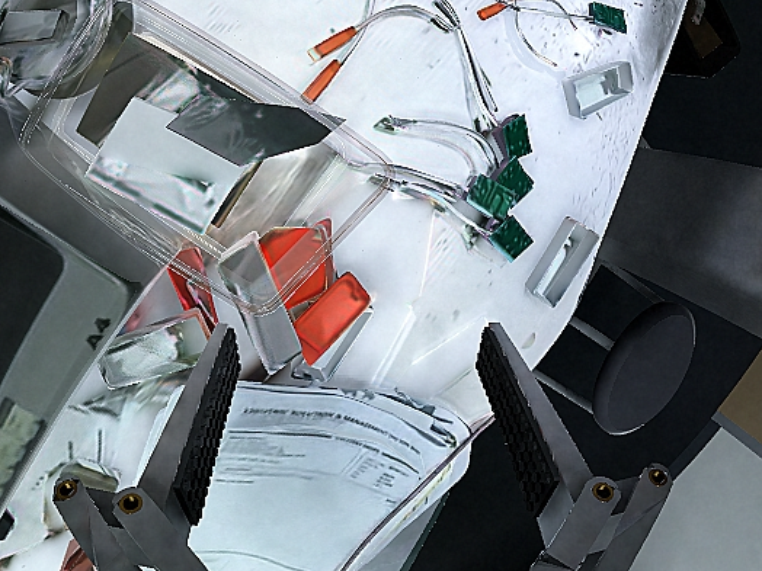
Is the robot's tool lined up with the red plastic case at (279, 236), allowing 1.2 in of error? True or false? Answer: false
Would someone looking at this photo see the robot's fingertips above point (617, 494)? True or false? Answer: true
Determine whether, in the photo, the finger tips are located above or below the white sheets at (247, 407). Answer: above
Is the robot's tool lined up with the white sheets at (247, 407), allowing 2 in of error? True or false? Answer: false
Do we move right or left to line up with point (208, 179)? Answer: left
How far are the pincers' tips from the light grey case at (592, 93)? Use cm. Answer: 27.7 cm
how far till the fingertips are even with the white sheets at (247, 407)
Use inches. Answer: 2.6 in
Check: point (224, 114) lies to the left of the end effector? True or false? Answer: true
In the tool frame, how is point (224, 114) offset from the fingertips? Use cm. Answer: left: 6.6 cm, up: 7.8 cm, forward: 7.2 cm
